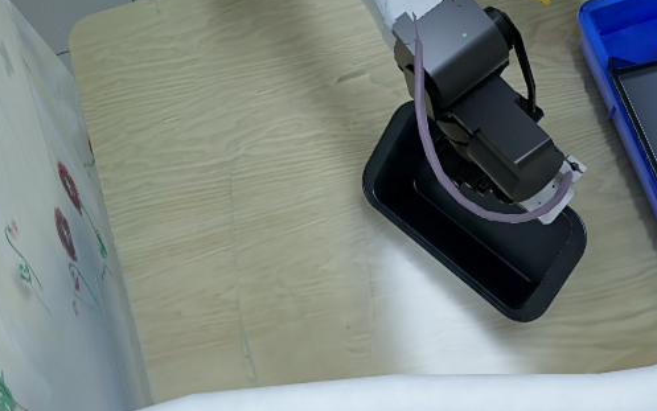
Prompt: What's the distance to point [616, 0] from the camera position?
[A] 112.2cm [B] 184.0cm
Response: A

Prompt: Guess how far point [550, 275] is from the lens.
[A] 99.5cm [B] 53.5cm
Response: A

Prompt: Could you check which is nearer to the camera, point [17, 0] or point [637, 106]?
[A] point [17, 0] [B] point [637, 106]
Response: B

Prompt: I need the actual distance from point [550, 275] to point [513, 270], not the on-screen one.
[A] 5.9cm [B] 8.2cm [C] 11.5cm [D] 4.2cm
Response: B

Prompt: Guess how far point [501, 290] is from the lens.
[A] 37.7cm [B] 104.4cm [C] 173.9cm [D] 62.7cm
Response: B

